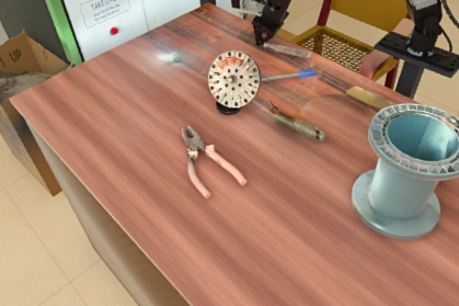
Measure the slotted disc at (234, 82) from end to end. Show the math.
Physical size ≈ 12.8 cm
Edge pixels: (234, 50), (234, 107)
Size in pixels = 107 - 50 = 57 px
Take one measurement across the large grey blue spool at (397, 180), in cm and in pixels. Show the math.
Physical size ≈ 22.8 cm
Edge pixels: (369, 226), (441, 110)
Size in pixels = √((441 - 369)² + (226 - 110)²) = 137 px
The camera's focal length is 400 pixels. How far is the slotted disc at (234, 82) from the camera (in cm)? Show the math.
Distance from the camera = focal length × physical size / size in pixels = 400 × 12.8 / 57 = 89.8 cm
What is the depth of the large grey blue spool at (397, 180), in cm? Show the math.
Distance from the camera = focal length × physical size / size in pixels = 400 × 22.8 / 137 = 66.6 cm
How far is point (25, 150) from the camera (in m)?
1.564
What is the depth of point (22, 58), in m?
1.760
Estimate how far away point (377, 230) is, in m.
0.702
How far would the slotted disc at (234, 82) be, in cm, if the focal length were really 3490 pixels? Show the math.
Distance from the camera = focal length × physical size / size in pixels = 3490 × 12.8 / 57 = 783.7 cm
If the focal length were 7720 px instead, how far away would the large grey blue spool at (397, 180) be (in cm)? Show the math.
Distance from the camera = focal length × physical size / size in pixels = 7720 × 22.8 / 137 = 1284.8 cm
